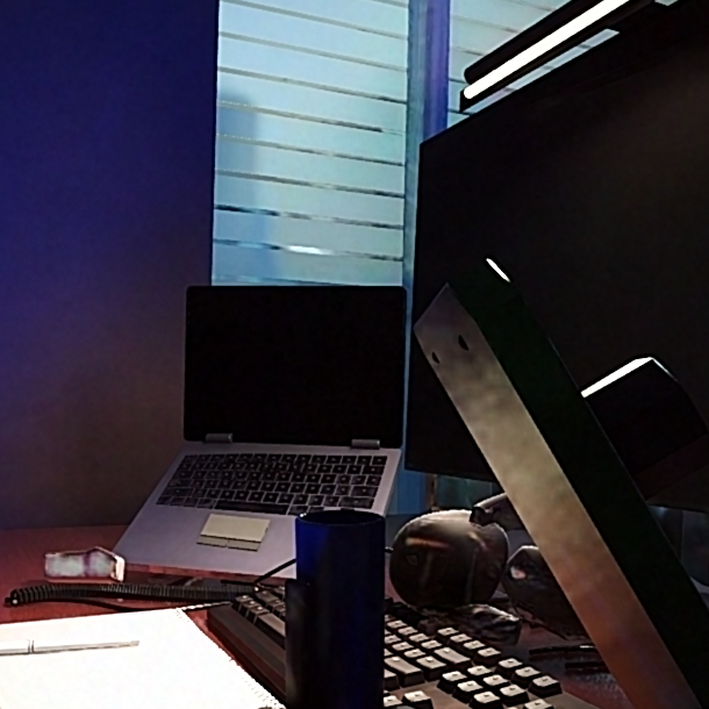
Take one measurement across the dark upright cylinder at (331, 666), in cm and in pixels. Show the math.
Real size ≈ 1.1 cm
Edges: (286, 666), (384, 667)
Apparent size = √((384 - 286)² + (667 - 666)²) = 98 px
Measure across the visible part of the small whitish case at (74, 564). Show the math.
Real size ≈ 8.5 cm
Edges: (43, 564), (124, 564)
Apparent size = 124 - 43 = 81 px
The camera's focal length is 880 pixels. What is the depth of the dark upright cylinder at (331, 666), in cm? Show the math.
Distance = focal length · real size / apparent size = 880 · 1.1 / 98 = 9.9 cm
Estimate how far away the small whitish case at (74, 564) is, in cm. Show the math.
Distance = focal length · real size / apparent size = 880 · 8.5 / 81 = 92.3 cm
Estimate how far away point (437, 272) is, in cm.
104.9
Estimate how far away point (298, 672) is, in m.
0.096
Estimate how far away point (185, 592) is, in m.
0.891
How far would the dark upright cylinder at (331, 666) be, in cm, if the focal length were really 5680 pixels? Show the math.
Distance = focal length · real size / apparent size = 5680 · 1.1 / 98 = 63.8 cm
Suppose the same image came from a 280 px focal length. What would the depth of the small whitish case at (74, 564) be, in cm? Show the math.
Distance = focal length · real size / apparent size = 280 · 8.5 / 81 = 29.4 cm
